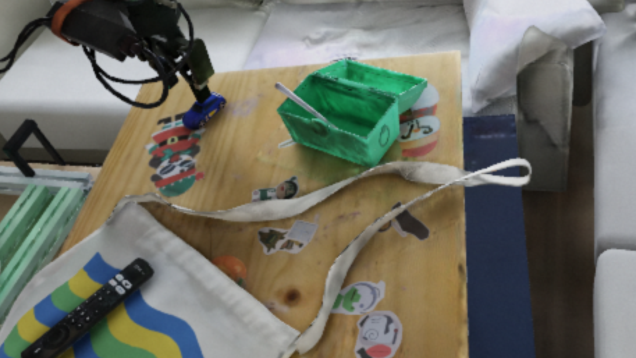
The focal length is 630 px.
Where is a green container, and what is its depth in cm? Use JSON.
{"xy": [355, 88], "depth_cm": 80.9}
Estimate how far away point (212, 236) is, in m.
0.76
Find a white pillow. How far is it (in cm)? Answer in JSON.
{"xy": [561, 7], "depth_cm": 161.2}
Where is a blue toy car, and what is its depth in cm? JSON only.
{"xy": [205, 112], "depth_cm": 89.6}
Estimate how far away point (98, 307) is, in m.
0.69
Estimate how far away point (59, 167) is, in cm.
123.2
